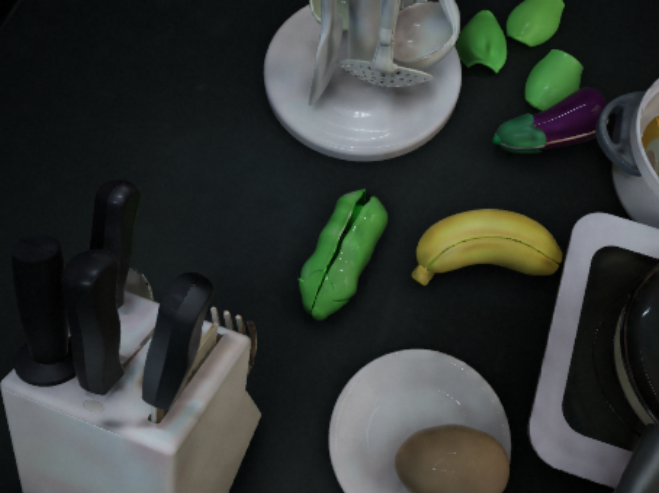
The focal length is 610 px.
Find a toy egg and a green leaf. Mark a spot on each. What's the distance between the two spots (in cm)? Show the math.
Toy egg: at (430, 469), depth ≈ 30.0 cm
Green leaf: at (537, 23), depth ≈ 44.7 cm
Offset across the image ≈ 29.0 cm
Depth offset = 44.7 - 30.0 = 14.7 cm
Total distance = √(offset across the image² + depth offset²) = √(29.0² + 14.7²) = 32.5 cm
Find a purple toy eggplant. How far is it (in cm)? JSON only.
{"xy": [588, 105], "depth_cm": 39.6}
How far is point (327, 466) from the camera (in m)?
0.34
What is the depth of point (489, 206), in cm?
40.6
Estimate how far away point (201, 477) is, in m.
0.26
